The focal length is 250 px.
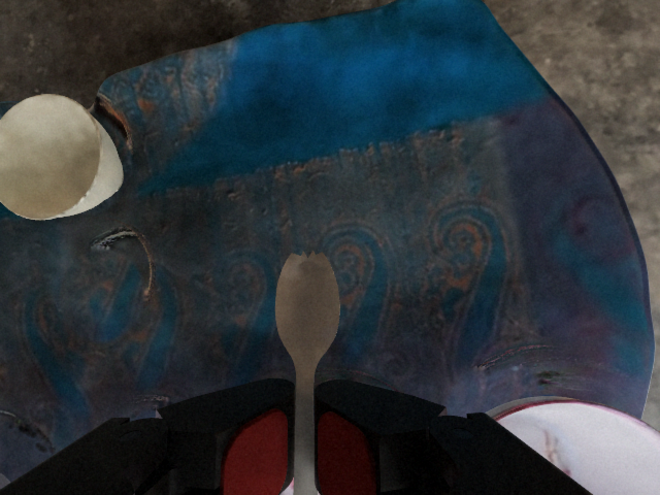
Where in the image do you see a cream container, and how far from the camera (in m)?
(41,141), 0.213 m

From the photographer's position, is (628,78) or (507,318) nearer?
(507,318)

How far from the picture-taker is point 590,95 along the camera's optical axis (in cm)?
65.8

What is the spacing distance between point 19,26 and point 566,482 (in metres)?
1.49

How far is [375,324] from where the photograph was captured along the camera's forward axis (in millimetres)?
212

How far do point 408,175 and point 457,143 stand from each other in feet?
0.15

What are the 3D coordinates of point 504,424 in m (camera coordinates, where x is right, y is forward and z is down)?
(0.137, 0.196, 0.139)

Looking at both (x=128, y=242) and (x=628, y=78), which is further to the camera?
(x=628, y=78)

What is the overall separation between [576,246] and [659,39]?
97.1 centimetres

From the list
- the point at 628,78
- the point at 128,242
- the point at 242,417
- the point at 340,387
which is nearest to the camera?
the point at 242,417

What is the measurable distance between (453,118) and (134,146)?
286 millimetres

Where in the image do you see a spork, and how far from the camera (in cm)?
[304,279], 13.8 cm

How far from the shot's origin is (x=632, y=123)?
647 mm

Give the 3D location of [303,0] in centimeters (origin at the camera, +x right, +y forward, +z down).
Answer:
(-7.7, 72.8, -72.2)

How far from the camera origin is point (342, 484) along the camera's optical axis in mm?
92

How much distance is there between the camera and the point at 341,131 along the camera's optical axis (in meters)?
0.21

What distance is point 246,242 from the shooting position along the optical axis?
225 millimetres

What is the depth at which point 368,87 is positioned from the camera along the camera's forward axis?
20.7cm

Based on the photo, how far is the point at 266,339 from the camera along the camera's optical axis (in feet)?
0.72
